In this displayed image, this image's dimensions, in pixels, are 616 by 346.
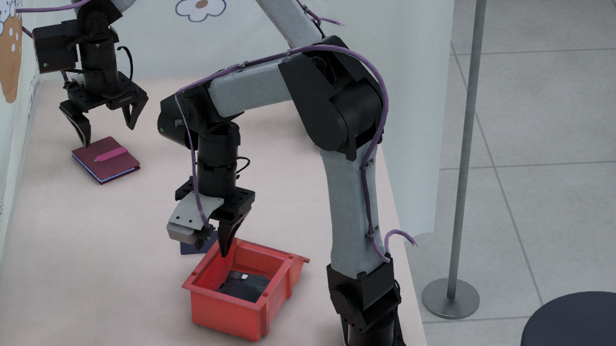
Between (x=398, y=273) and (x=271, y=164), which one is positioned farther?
(x=271, y=164)

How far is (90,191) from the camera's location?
6.756 feet

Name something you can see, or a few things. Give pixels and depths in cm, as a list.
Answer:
- maroon rectangular slab [100,164]: 209.8 cm
- red-orange box [258,315]: 174.6 cm

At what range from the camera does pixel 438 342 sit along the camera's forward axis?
2.820 meters

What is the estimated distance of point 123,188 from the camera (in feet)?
6.776

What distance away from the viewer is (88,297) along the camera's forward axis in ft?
6.064

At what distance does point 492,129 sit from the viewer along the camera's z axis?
11.544ft

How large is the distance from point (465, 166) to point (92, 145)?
0.906 metres

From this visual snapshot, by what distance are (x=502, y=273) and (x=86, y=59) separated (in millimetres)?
1408

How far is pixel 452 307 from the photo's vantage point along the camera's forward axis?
9.507 ft

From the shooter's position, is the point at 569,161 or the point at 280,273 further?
the point at 569,161

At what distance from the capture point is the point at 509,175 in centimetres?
334.2

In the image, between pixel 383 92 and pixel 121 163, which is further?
pixel 121 163

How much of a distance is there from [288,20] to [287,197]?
298mm

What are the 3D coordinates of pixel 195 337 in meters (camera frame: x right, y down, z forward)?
(-0.165, 0.241, 1.779)

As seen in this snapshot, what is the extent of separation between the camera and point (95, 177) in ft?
6.819

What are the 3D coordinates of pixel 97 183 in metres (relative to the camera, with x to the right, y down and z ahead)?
(-0.359, 0.018, 2.077)

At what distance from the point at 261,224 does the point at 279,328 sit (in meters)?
0.245
